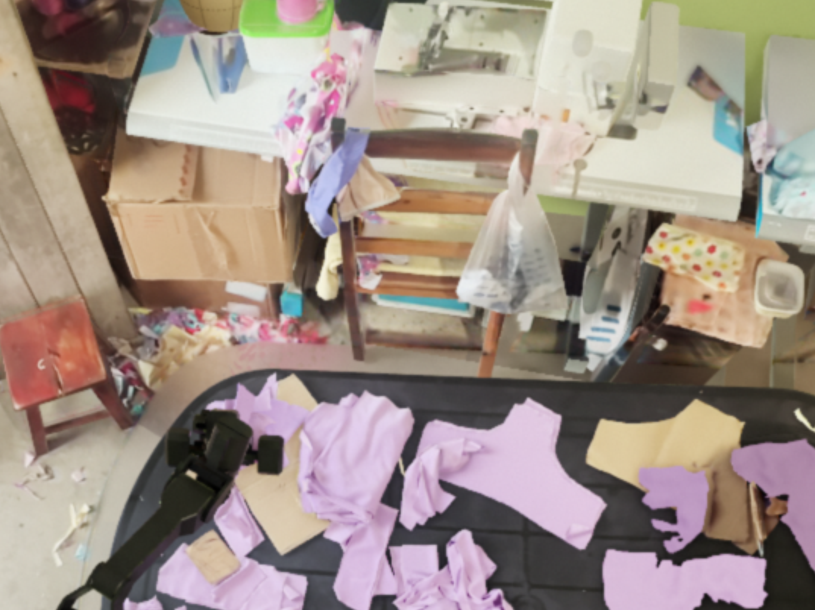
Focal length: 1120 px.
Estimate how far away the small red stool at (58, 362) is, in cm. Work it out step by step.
Real size ≈ 27.9 cm
Edge pixels: (42, 311), (78, 426)
Size in the image = √((78 - 42)² + (426 - 311)²) = 121 px
Distance = focal length × real size / size in the image = 1120 × 27.9 / 121 = 258.2 cm
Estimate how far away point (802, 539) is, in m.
1.752
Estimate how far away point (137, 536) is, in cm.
152.3
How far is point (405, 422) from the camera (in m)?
1.869
